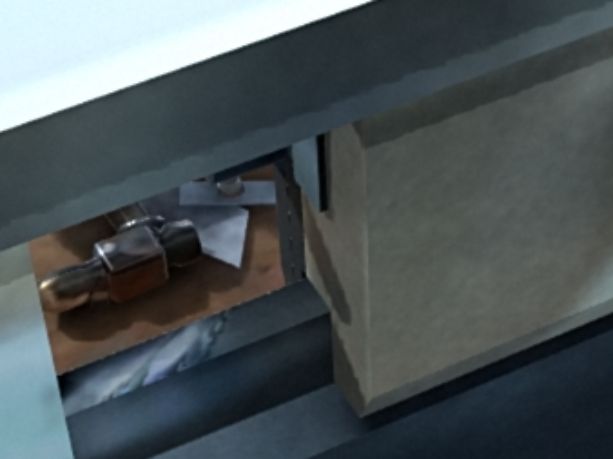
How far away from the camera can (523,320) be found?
46.0cm

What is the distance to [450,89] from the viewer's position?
1.295 ft

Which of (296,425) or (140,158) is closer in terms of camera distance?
(140,158)

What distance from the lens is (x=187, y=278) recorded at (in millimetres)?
783

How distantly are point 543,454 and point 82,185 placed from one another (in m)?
0.215

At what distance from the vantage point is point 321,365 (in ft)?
1.543

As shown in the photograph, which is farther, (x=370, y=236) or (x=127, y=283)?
(x=127, y=283)

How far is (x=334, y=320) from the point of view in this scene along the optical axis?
457 millimetres

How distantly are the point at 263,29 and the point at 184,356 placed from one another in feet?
0.450

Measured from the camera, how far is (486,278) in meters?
0.443

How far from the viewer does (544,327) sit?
468mm

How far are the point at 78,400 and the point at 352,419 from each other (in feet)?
0.248

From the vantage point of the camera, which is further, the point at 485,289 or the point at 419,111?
the point at 485,289

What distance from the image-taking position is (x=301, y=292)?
46.3cm

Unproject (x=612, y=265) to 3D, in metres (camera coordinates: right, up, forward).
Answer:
(0.077, -0.009, 0.463)

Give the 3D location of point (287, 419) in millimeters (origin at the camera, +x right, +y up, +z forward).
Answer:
(-5, -49, 472)

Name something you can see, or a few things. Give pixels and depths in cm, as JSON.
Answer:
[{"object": "grey hammer", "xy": [131, 265], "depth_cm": 76.1}]

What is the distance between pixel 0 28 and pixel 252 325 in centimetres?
16.6
